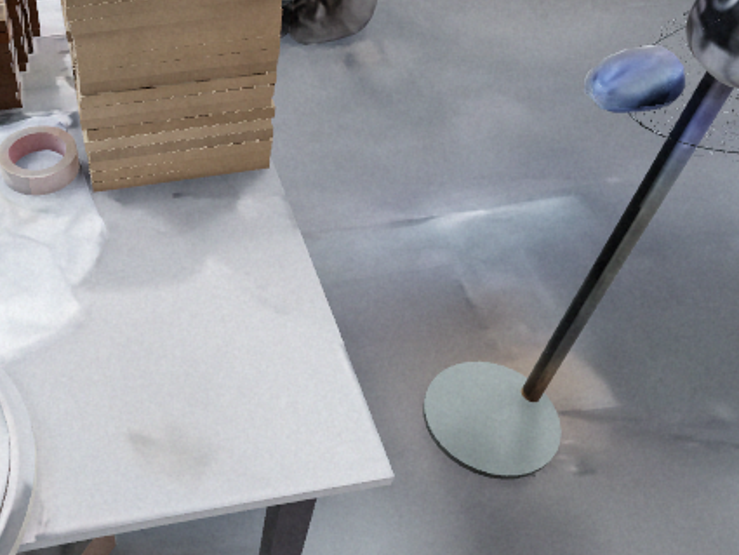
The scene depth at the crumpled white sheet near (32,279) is 92.2 centimetres.
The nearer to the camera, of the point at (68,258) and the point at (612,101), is the point at (68,258).
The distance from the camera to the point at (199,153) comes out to 106.2 centimetres.
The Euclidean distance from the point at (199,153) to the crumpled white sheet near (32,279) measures 28.6 centimetres.
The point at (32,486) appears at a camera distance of 74.0 centimetres.
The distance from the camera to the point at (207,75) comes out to 98.4 centimetres.
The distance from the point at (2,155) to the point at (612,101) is 96.8 centimetres.
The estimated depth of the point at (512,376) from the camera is 203.6 centimetres.
